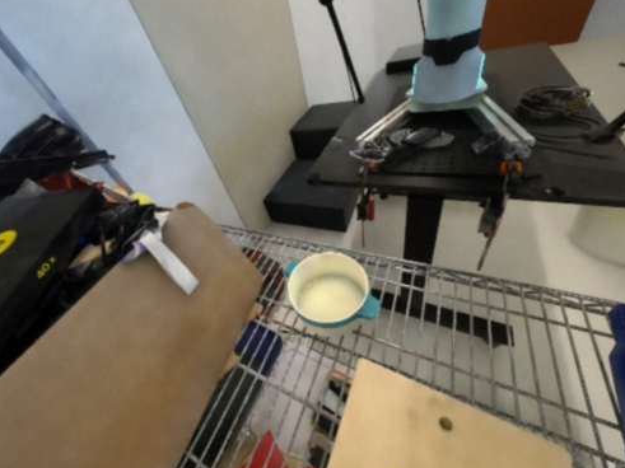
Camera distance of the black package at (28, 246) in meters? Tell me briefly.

Close to 0.262 metres.

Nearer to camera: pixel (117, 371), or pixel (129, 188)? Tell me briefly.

That's pixel (117, 371).

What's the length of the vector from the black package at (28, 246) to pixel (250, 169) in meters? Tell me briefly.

Best guess: 1.194 metres.

